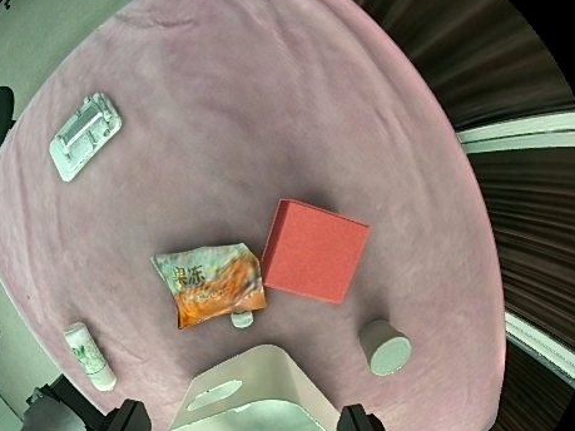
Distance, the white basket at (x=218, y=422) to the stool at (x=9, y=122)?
1.140 meters.

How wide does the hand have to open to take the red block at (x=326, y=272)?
0.080 meters.

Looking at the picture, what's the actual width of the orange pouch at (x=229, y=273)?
0.097 meters.

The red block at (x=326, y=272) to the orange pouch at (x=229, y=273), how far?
0.093 meters.

